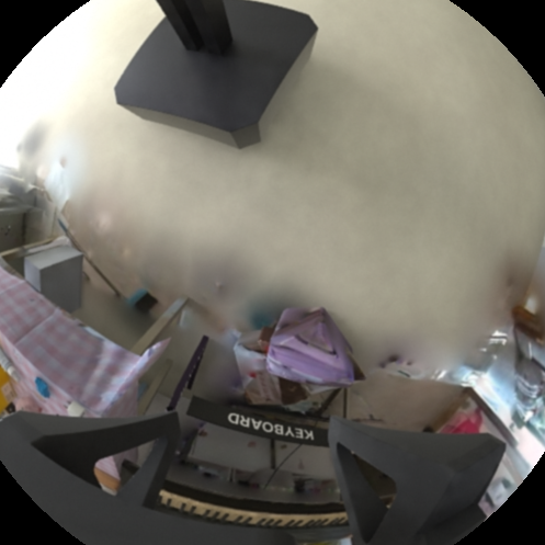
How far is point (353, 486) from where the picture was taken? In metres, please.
0.054
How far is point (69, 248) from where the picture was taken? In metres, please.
0.882
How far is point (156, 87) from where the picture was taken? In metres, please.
0.507
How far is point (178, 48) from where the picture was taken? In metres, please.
0.461
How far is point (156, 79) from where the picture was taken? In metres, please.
0.497
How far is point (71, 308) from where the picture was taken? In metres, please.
0.914
